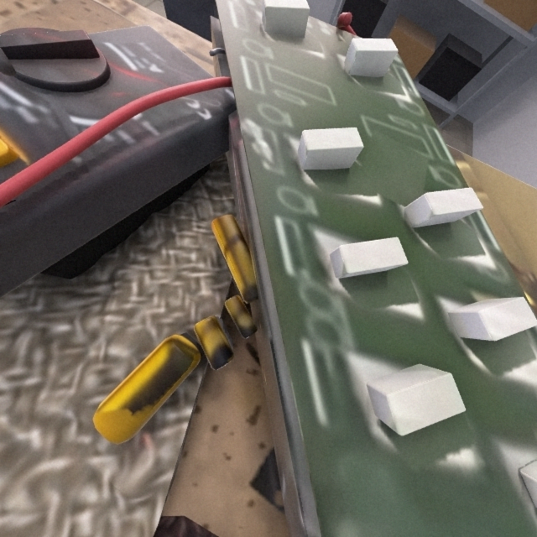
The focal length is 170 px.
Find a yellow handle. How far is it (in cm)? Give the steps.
Position in the image: (151, 395)
Edges: (131, 373), (162, 404)
Size in the image = sqrt((162 - 131)**2 + (404 - 373)**2) = 44 px
Actual size ~ 1.5 cm
Depth = focal length * actual size / size in the image = 170 * 1.5 / 44 = 5.8 cm
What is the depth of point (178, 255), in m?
0.096
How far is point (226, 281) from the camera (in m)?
0.097
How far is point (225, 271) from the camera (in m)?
0.100
